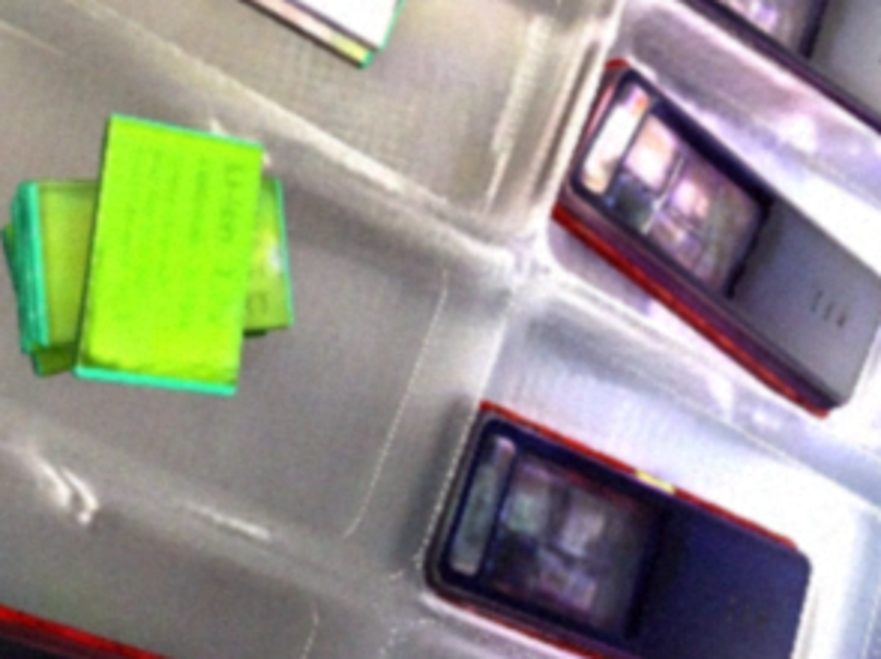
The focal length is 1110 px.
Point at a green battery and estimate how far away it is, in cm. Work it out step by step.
Pixel: (199, 196)
Opposite edges: (152, 386), (187, 129)
Size in pixels = √((187 − 152)² + (386 − 129)²) = 259 px
Actual size ≈ 5.6 cm
Depth = focal length × actual size / size in pixels = 1110 × 5.6 / 259 = 24.0 cm
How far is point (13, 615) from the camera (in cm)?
23.7
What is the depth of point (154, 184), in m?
0.237
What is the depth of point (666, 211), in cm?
31.6
